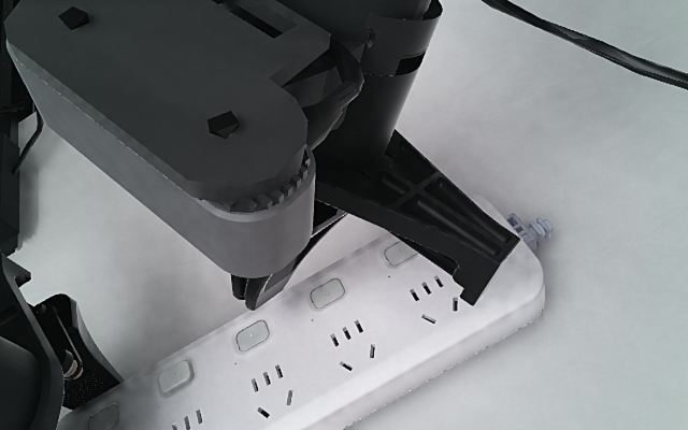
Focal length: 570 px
### Looking at this photo, what's the depth of point (631, 156)? Measure in centimeters. Tell me briefly.
In camera coordinates, point (631, 156) has a depth of 29.9 cm.

### Looking at this photo, what's the depth of point (197, 158)? Measure in centimeters. Tell me briefly.
In camera coordinates, point (197, 158) has a depth of 10.2 cm.

### Looking at this photo, what's the depth of point (58, 151)? Measure in centimeters. Tell me briefly.
In camera coordinates, point (58, 151) has a depth of 49.0 cm.

### Looking at this photo, what's the depth of point (549, 390)? Measure in centimeters. Tell me briefly.
In camera coordinates, point (549, 390) has a depth of 24.4 cm.

### Looking at this photo, what's the depth of point (75, 69)? Measure in centimeters. Tell me briefly.
In camera coordinates, point (75, 69) has a depth of 11.3 cm.

### Looking at this photo, what's the depth of point (544, 1)? Measure in centimeters. Tell me briefly.
In camera coordinates, point (544, 1) has a depth of 39.3 cm.

### What's the distance to point (502, 239) from the camera position? Measure in centimeters. Tell me briefly.
Relative to the camera, point (502, 239) sits at a depth of 18.4 cm.

